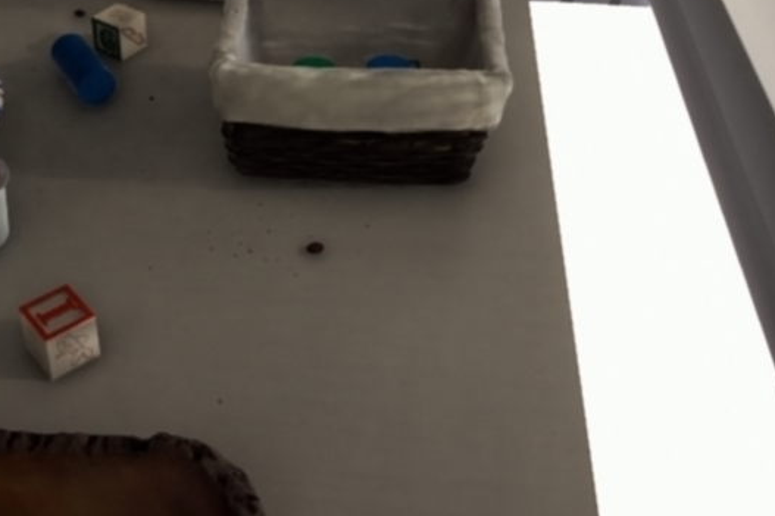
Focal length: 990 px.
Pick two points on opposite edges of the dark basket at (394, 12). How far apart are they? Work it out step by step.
Real size ≈ 17.8 cm
Edges: (207, 69), (512, 83)
Size in the image = √((512 − 207)² + (83 − 69)²) = 305 px
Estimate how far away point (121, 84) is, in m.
0.74
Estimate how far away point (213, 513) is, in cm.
39.5
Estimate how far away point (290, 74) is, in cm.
58.8
